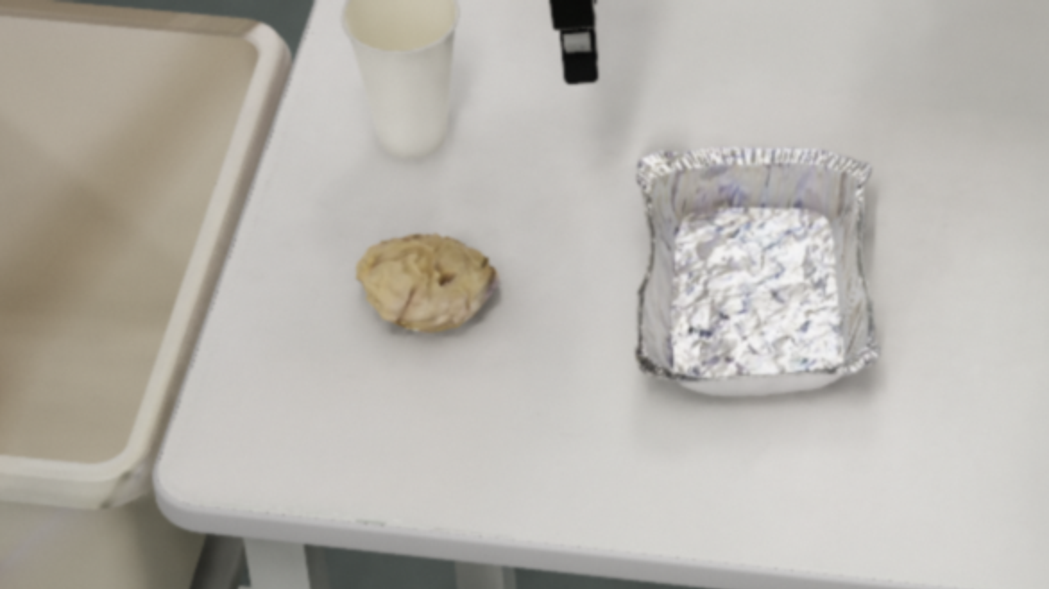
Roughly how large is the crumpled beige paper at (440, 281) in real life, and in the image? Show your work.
True size: about 8.9 cm
Opposite edges: (363, 287), (499, 278)
Size in the image = sqrt((499 - 363)^2 + (287 - 278)^2) = 136 px
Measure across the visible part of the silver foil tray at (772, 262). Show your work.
True size: about 14.2 cm
Opposite edges: (646, 271), (864, 271)
Size in the image = 864 - 646 = 218 px
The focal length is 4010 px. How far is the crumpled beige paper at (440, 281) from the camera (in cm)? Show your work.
Depth = focal length * true size / size in the image = 4010 * 8.9 / 136 = 262.4 cm
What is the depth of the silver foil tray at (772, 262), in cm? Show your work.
Depth = focal length * true size / size in the image = 4010 * 14.2 / 218 = 261.2 cm
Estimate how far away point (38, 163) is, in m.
2.93
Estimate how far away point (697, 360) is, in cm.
261.2
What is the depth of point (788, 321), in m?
2.63
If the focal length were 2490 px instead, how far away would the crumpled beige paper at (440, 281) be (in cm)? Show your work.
Depth = focal length * true size / size in the image = 2490 * 8.9 / 136 = 162.9 cm
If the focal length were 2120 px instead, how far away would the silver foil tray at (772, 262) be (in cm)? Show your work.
Depth = focal length * true size / size in the image = 2120 * 14.2 / 218 = 138.1 cm
